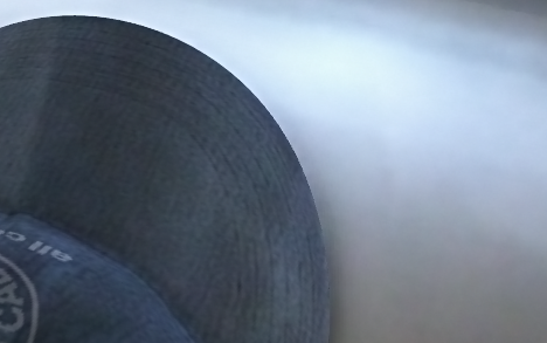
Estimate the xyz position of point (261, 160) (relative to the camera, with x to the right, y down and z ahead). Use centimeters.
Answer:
(-0.3, -0.3, 23.9)

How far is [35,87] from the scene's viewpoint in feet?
0.75

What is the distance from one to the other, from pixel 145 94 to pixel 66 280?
2.94 inches

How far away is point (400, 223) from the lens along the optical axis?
26.2 cm

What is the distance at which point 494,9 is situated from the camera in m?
0.34

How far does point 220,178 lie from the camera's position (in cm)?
22.5

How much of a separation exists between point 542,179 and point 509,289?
4.7 centimetres

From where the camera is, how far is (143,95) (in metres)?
0.23

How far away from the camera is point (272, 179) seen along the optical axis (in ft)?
0.78

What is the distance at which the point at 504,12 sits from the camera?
343 millimetres

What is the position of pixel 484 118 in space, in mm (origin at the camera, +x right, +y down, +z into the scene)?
(67, -17, 299)

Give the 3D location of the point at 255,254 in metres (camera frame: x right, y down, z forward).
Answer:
(-0.004, 0.020, 0.218)

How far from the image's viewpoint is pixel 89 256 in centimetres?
18.5

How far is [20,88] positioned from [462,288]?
0.421 feet

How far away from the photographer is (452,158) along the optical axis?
0.28 meters

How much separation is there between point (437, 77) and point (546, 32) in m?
0.05

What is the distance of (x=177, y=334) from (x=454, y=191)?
0.12m
